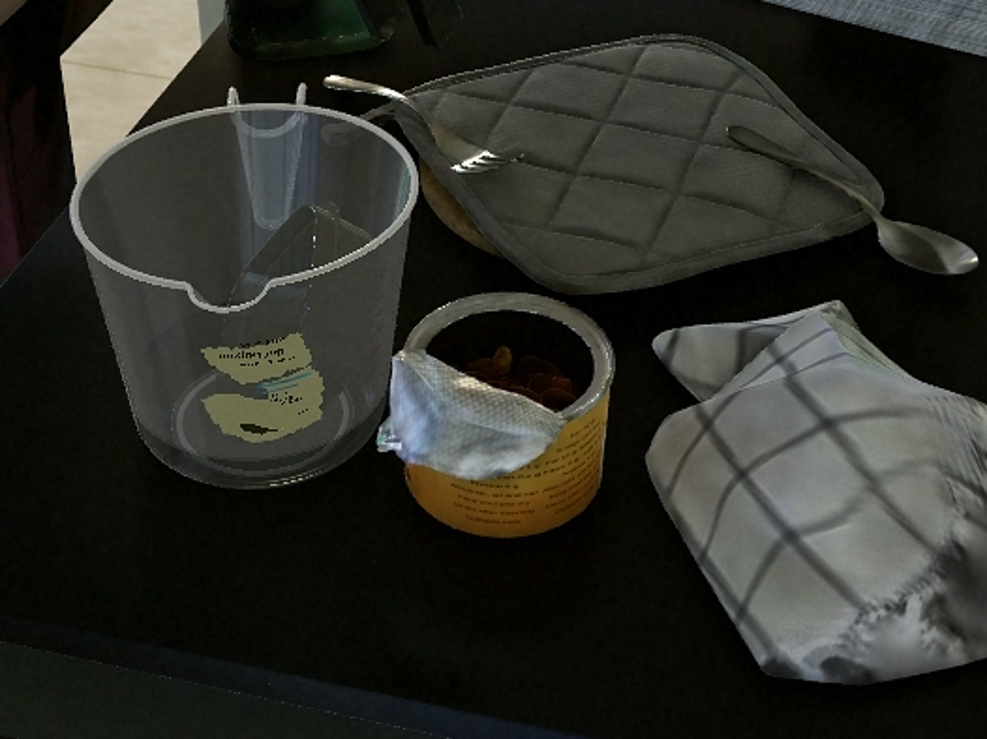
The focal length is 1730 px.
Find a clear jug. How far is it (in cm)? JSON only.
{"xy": [205, 409], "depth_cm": 68.1}
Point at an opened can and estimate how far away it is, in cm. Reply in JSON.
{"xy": [445, 430], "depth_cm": 66.0}
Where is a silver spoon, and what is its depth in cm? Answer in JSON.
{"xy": [942, 250], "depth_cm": 87.5}
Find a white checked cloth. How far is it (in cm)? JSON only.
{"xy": [884, 537], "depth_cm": 65.8}
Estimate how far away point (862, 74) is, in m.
1.027
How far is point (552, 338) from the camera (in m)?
0.744
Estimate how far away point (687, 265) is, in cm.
83.4
